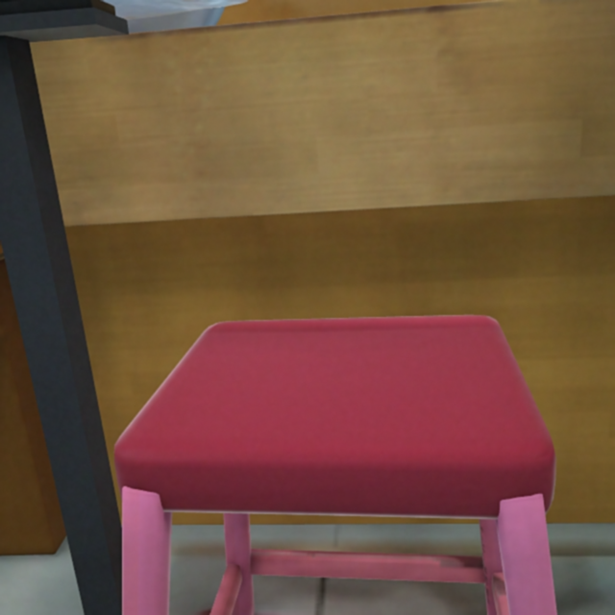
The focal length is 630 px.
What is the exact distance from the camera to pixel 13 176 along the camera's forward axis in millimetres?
548

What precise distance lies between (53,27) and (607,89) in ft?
1.687

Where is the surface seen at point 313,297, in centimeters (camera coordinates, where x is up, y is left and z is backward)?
(1.3, -0.8, -81.4)

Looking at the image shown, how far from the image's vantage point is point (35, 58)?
0.663 m

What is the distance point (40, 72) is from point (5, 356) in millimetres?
357

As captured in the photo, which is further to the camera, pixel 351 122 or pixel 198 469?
pixel 351 122

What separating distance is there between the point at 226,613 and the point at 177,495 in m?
0.337

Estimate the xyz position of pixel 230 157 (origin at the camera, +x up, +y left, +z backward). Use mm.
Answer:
(162, 83, -677)

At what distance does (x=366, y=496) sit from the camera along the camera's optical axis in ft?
1.198

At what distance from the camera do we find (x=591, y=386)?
0.820 meters

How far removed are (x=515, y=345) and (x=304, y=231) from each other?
1.017 ft

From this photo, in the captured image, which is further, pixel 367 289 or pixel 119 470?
pixel 367 289

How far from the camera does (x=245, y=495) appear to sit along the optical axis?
37.6 centimetres

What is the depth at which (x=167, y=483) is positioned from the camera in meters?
0.381

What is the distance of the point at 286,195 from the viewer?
2.247 feet

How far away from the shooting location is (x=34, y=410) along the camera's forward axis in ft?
2.827

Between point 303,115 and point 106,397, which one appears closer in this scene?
point 303,115
